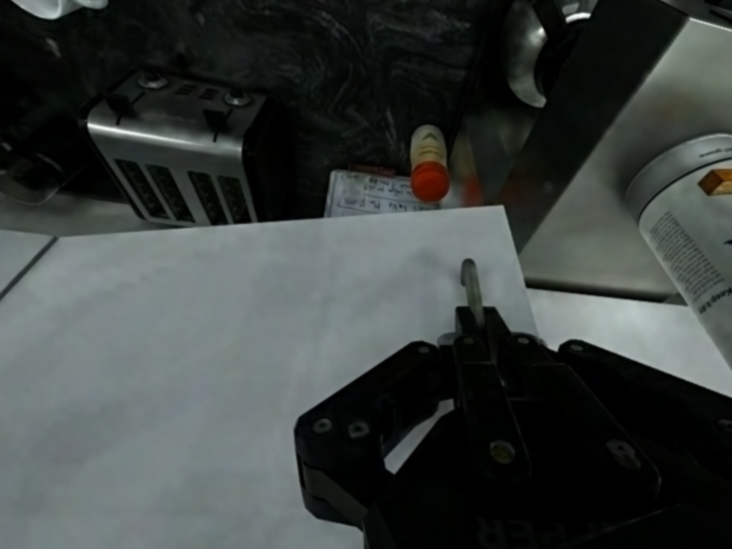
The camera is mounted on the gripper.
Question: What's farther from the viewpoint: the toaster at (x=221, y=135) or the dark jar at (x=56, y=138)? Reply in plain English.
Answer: The dark jar is the more distant one.

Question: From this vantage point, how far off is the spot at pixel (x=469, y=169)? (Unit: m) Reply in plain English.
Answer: 0.492m from the camera.

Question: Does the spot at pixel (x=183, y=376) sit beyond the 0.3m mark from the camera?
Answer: no

